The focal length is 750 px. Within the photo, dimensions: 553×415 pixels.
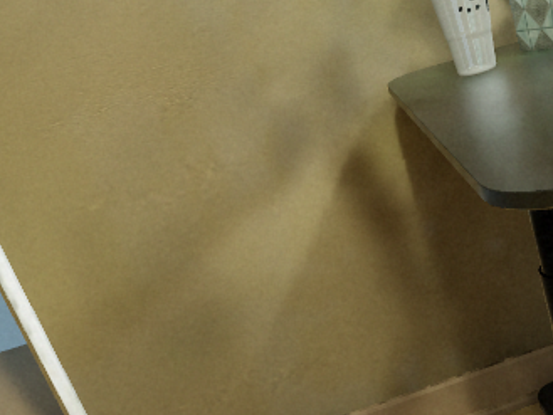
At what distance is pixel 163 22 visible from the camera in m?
1.280

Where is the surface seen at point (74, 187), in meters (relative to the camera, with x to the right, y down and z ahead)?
(-0.307, -0.031, 1.357)

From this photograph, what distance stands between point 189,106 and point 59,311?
0.417 metres

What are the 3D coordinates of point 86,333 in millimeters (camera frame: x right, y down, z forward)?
(-306, 218, 1428)

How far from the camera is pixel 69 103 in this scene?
4.330 ft

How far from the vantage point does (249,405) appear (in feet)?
4.802

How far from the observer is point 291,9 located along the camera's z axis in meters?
1.265

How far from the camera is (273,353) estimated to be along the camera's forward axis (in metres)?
1.434

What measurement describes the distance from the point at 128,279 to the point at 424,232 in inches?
20.18

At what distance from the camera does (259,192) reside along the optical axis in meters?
1.350

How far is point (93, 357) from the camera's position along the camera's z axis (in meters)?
1.440

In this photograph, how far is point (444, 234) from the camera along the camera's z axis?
1.362 metres

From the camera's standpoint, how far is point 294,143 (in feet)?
4.347

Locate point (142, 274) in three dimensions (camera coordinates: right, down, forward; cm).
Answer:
(-21.3, 11.6, 139.6)
